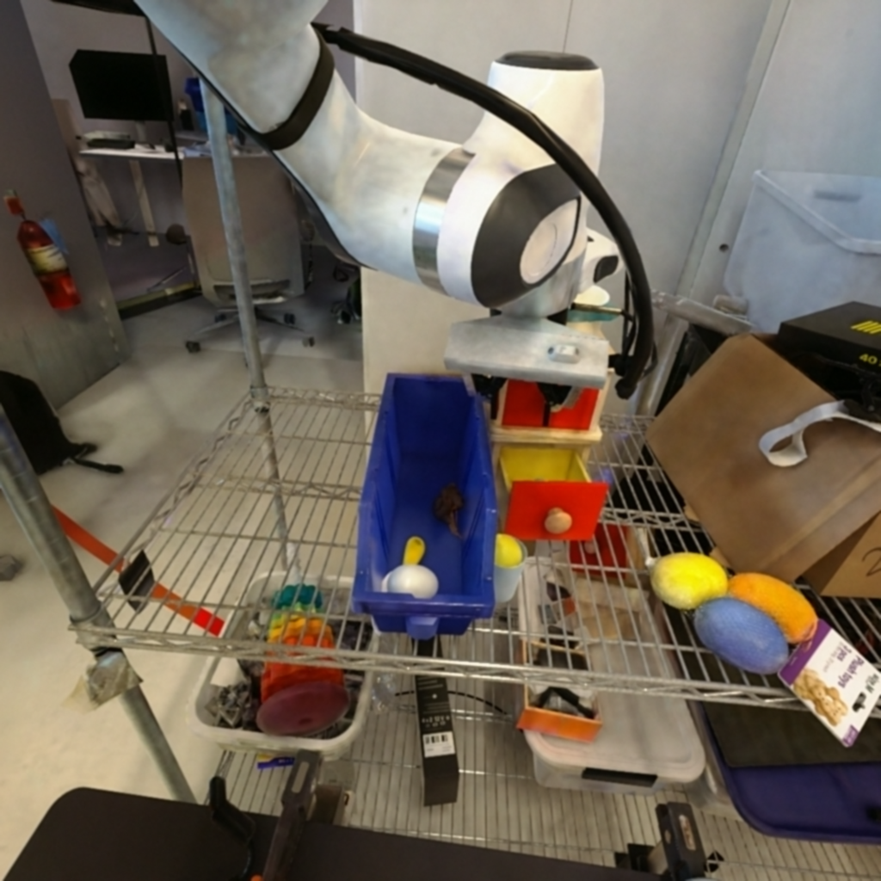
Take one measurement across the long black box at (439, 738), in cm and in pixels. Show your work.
Physical span ≈ 6.4 cm
Endpoints: (418, 740), (454, 737)
Apparent span = √((454 − 418)² + (740 − 737)²) = 36 px
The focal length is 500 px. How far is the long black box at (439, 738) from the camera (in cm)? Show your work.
Distance from the camera = focal length × physical span ÷ apparent span = 500 × 6.4 ÷ 36 = 88.9 cm
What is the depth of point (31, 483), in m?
0.420
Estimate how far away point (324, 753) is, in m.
0.850
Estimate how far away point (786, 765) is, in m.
0.794
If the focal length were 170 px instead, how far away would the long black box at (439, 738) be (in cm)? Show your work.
Distance from the camera = focal length × physical span ÷ apparent span = 170 × 6.4 ÷ 36 = 30.2 cm
